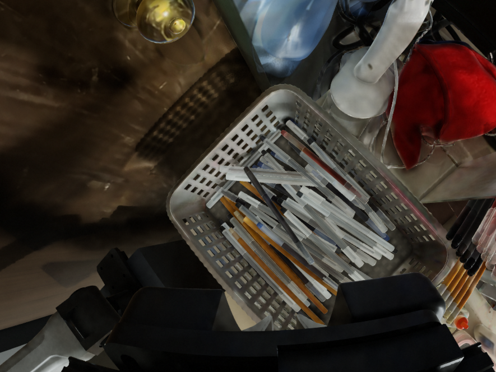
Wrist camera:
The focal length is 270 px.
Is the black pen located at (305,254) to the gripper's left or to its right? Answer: right
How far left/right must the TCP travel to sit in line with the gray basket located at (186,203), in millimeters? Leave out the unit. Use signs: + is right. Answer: -116
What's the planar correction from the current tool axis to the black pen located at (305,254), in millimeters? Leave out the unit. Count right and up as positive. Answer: (33, -64)
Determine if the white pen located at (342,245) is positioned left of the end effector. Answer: nope
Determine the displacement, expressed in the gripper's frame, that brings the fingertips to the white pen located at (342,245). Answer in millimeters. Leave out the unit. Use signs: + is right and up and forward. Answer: (77, -54, 155)
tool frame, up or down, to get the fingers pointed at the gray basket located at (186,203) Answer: down
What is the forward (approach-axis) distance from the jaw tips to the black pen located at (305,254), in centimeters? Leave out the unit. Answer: 15.4
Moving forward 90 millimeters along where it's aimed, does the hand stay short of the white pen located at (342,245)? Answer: yep
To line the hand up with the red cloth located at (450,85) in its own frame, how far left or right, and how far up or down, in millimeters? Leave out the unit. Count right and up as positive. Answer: (182, 141)
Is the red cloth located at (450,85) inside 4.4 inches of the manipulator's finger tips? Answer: nope
